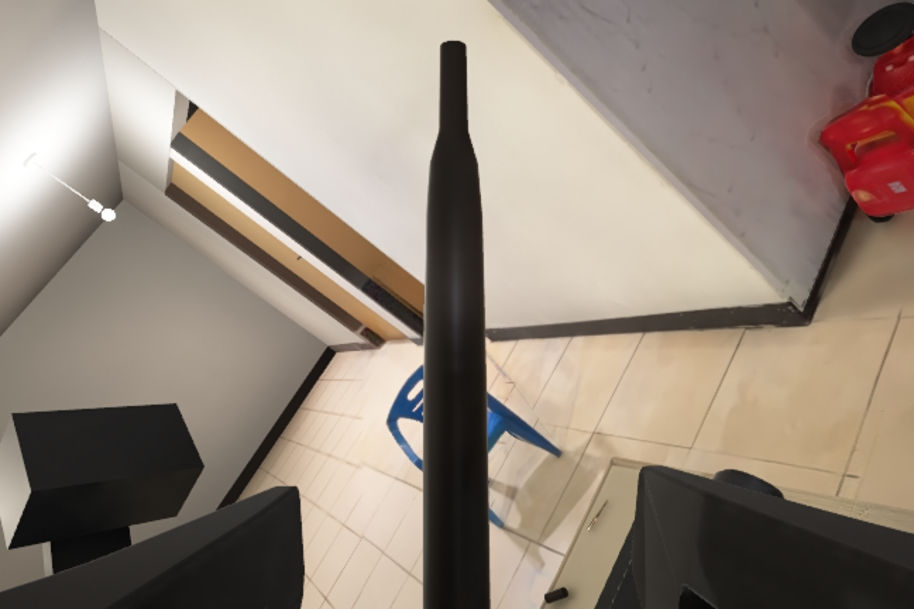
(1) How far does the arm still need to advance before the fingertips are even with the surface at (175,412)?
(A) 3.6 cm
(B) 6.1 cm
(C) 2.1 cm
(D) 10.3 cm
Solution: (D)
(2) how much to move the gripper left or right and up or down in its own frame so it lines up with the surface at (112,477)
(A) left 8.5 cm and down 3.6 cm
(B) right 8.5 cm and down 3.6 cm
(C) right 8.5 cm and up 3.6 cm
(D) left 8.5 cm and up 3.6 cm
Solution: (A)
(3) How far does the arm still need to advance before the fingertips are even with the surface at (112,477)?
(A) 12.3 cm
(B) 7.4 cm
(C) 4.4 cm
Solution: (B)
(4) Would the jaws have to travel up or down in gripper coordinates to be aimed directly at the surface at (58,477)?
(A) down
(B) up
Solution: (A)
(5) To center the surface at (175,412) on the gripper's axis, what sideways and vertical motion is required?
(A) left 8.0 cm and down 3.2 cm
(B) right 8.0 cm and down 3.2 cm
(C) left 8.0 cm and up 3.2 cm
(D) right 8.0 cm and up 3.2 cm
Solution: (A)
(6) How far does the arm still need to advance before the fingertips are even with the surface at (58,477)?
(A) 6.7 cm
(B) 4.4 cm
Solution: (A)
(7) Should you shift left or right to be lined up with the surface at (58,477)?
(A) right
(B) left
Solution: (B)
